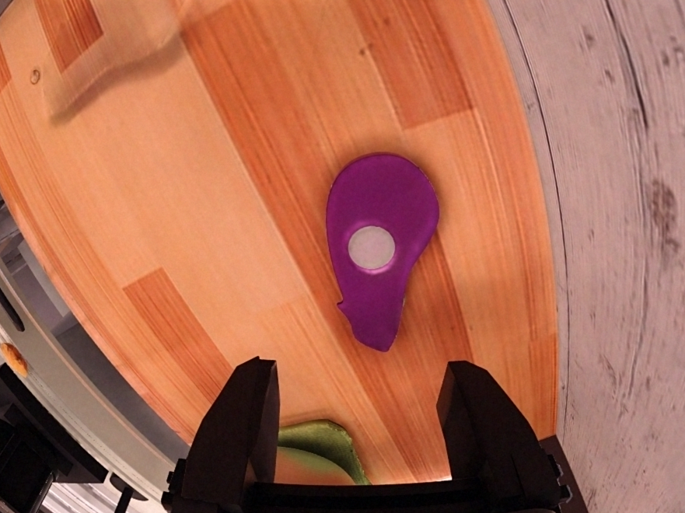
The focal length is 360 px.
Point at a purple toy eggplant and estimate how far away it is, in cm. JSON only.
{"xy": [372, 255], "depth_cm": 13.7}
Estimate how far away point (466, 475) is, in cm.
8.0
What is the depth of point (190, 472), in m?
0.066
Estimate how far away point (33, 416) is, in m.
0.217
